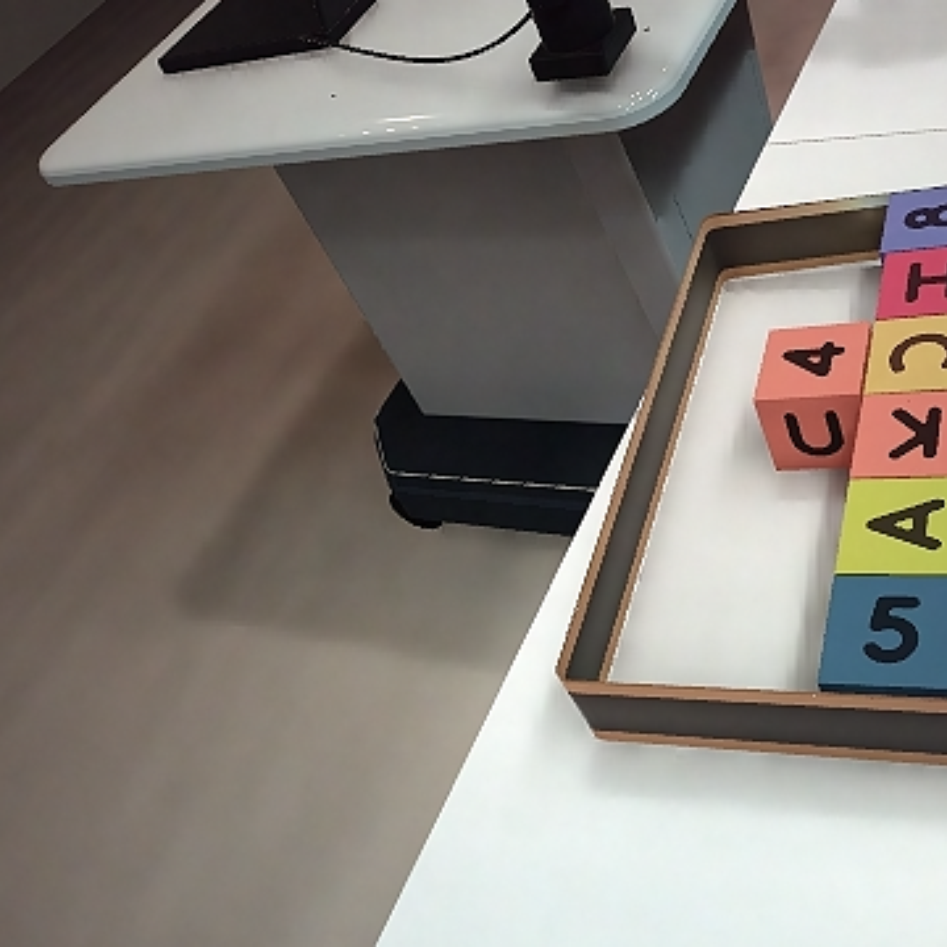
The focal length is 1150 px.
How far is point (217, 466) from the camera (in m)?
2.088
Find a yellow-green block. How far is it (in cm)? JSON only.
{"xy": [927, 519], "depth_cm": 45.5}
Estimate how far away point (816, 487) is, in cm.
55.2
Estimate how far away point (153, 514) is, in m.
2.056
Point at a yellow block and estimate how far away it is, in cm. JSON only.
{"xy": [900, 356], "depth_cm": 52.1}
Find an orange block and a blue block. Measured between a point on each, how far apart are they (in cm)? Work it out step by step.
Orange block: at (803, 427), depth ≈ 54.0 cm
Blue block: at (869, 635), depth ≈ 42.8 cm
Offset across the image ≈ 8.2 cm
Depth offset = 54.0 − 42.8 = 11.2 cm
Total distance = √(offset across the image² + depth offset²) = √(8.2² + 11.2²) = 13.9 cm
